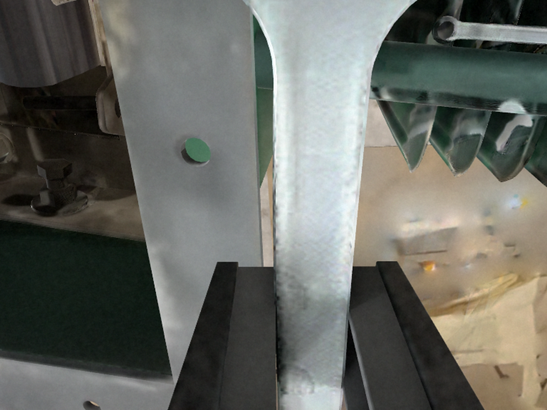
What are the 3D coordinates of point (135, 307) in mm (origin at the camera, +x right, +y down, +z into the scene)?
(-78, 58, 236)

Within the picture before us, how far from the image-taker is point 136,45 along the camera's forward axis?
11.9 cm

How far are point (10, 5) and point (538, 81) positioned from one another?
371mm

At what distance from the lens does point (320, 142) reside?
0.059m

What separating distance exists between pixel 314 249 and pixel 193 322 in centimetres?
11.2

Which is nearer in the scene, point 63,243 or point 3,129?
point 63,243

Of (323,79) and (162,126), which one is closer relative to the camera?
(323,79)

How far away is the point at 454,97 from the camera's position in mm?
329

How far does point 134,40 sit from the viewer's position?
0.118 metres

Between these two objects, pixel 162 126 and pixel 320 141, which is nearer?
pixel 320 141

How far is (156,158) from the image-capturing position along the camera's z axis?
134mm

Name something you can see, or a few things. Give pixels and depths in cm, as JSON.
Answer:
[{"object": "long ring spanner", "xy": [475, 29], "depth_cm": 31.6}]

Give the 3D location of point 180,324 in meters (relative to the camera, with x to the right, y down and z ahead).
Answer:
(-0.037, 0.048, 0.166)

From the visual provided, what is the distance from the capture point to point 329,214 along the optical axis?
2.50 inches

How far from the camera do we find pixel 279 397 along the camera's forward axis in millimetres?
84

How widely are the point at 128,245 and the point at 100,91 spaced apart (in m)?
0.107

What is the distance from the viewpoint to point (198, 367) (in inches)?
2.36

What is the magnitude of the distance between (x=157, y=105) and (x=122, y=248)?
0.193m
